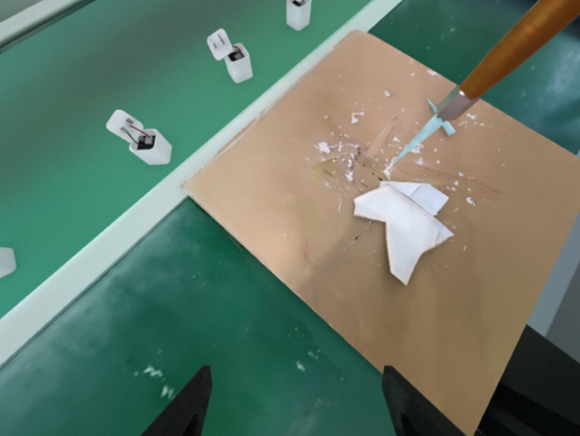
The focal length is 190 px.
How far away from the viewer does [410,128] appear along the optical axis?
263 mm

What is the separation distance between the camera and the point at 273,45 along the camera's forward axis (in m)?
0.313

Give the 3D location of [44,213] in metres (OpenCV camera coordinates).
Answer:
(-0.311, -0.005, 0.233)

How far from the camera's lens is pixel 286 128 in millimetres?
257

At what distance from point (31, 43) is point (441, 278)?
0.711 meters

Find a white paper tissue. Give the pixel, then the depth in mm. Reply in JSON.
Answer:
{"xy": [406, 242], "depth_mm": 218}

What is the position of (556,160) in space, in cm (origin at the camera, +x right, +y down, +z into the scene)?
(35.3, -7.6, 25.6)

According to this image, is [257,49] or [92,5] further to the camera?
[92,5]

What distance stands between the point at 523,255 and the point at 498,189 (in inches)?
3.25

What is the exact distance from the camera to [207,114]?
27.5cm

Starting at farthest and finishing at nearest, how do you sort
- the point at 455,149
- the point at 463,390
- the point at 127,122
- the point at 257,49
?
the point at 257,49
the point at 455,149
the point at 127,122
the point at 463,390

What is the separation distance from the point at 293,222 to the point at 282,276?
0.062m

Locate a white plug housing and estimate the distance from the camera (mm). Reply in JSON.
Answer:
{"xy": [146, 150], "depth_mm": 223}

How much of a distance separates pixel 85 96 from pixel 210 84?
18.9 centimetres

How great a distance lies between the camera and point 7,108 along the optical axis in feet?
0.895

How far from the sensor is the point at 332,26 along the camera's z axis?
0.327 metres

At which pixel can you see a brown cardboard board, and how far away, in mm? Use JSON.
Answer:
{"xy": [426, 335], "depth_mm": 200}

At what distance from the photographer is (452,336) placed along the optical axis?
200mm

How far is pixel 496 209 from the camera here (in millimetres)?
236

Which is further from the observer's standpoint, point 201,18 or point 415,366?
point 201,18
